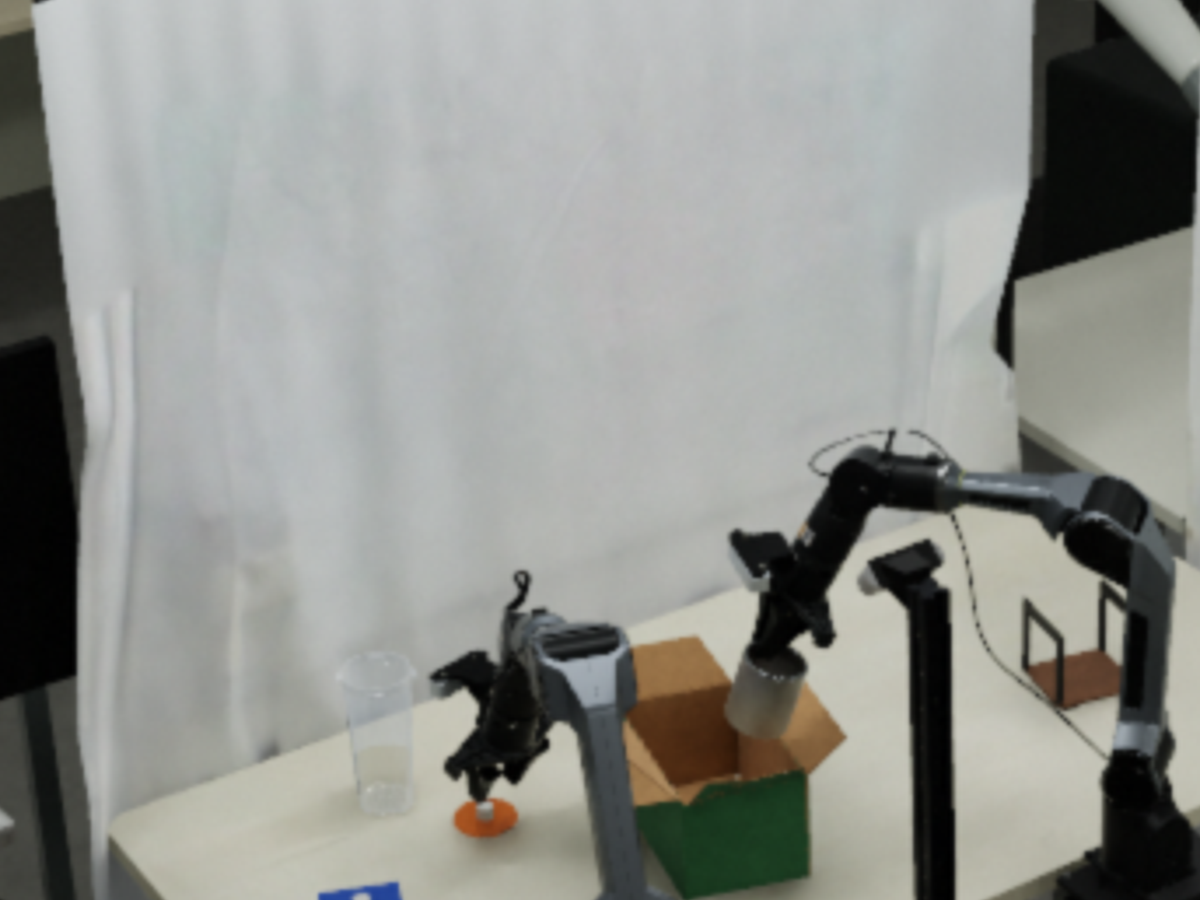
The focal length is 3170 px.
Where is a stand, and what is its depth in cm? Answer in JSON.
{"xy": [1103, 677], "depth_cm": 375.0}
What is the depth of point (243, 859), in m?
3.51
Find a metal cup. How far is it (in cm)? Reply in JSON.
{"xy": [753, 709], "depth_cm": 333.1}
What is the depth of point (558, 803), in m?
3.58
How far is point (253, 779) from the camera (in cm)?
365.0
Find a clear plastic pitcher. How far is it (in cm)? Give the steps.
Pixel: (390, 730)
Edges: (376, 651), (376, 811)
Apparent size = 811 − 651 = 160 px
Real size ≈ 18.0 cm
Depth = focal length × real size ÷ apparent size = 3170 × 18.0 ÷ 160 = 356.6 cm
